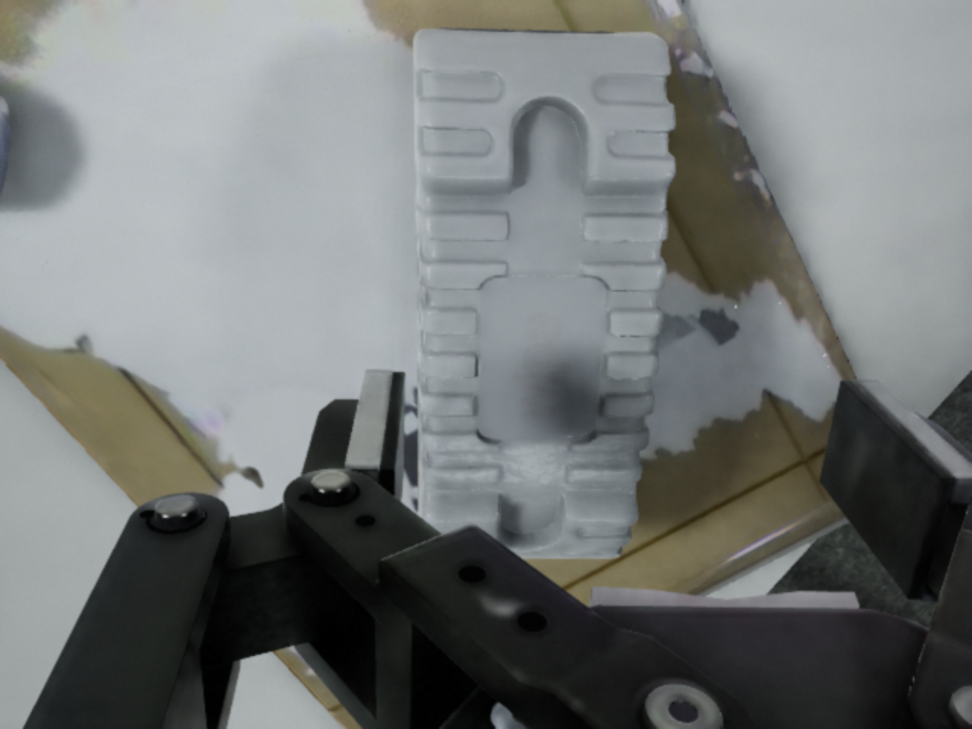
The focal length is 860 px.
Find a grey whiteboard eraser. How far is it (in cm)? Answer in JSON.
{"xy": [579, 190], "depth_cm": 18.9}
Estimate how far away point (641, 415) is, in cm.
20.3
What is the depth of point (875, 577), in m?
1.22
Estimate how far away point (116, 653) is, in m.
0.08
